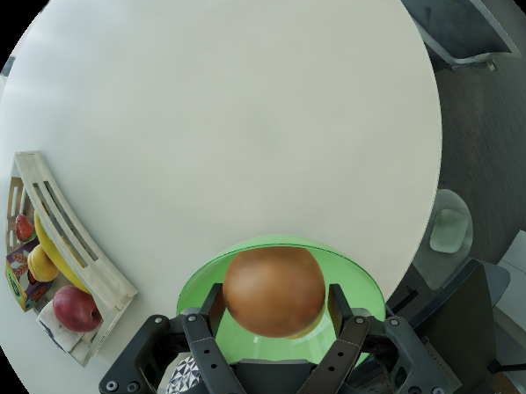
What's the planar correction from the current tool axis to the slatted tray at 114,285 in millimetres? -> Adjust 196 mm to the left and 41 mm down.
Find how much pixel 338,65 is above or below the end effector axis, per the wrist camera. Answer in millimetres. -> About 186 mm up.
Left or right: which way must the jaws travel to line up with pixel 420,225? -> From what I can see, right.
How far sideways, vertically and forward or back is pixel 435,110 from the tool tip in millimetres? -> Roughly 171 mm to the right, 157 mm up and 57 mm forward.
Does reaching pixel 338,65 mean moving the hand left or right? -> Confirmed: right.
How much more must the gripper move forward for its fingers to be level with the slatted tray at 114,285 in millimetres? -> Estimated 32 mm.
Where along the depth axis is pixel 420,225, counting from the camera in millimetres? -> It's roughly 202 mm from the lens.
